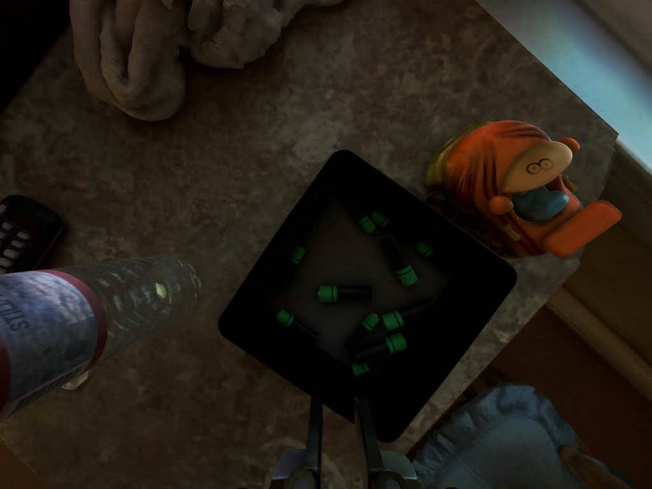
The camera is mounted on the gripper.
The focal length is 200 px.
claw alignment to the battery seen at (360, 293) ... 2.4 centimeters right / 4.9 centimeters up
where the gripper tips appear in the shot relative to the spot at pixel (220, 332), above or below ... below
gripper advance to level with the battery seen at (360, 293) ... 7.1 centimeters
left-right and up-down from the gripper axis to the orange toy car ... 12.3 centimeters right / 13.7 centimeters up
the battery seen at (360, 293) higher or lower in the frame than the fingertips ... higher
